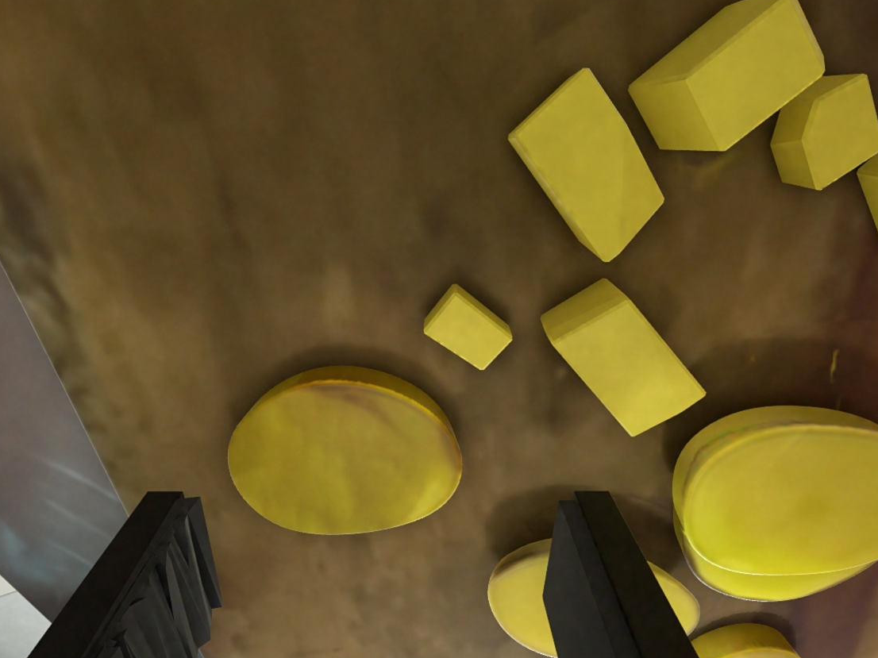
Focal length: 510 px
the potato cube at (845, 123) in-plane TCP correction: Right 80 millimetres / up 75 millimetres.
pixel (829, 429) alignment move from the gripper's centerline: Right 91 millimetres / up 19 millimetres.
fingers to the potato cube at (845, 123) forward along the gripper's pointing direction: 24 millimetres.
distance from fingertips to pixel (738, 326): 94 millimetres.
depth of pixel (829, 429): 105 millimetres.
